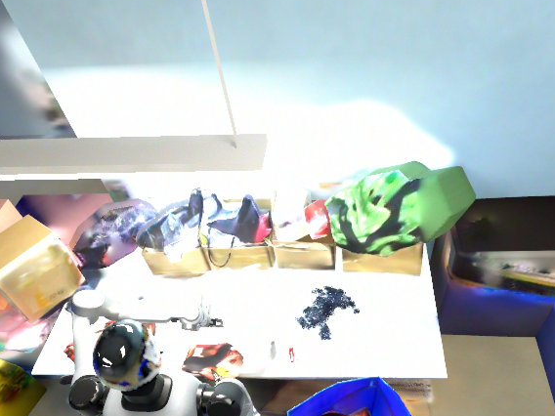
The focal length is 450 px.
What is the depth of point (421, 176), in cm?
208.6
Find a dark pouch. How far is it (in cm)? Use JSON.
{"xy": [253, 223], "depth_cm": 222.0}
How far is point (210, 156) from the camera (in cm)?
132.4
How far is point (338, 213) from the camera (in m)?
2.12
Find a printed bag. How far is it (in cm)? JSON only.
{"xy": [203, 357], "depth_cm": 199.5}
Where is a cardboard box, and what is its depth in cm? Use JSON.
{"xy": [190, 260], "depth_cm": 226.9}
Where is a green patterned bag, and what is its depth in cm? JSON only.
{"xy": [366, 210], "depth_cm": 206.0}
